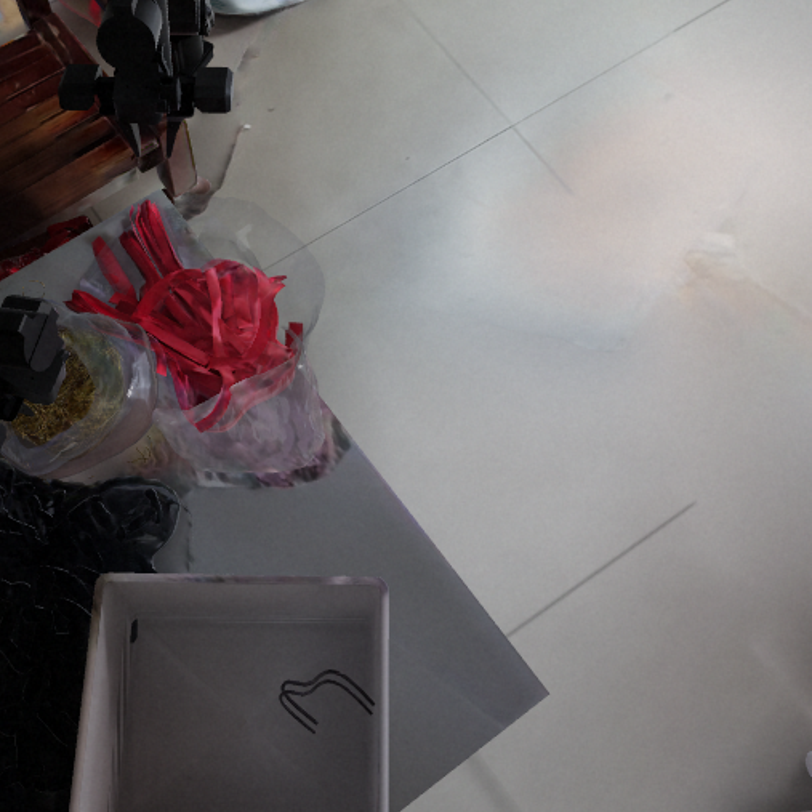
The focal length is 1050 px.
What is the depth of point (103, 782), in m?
1.018
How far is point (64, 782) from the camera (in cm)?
109.6
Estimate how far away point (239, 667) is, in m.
1.154
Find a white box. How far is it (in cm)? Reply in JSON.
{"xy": [249, 716], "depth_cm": 113.3}
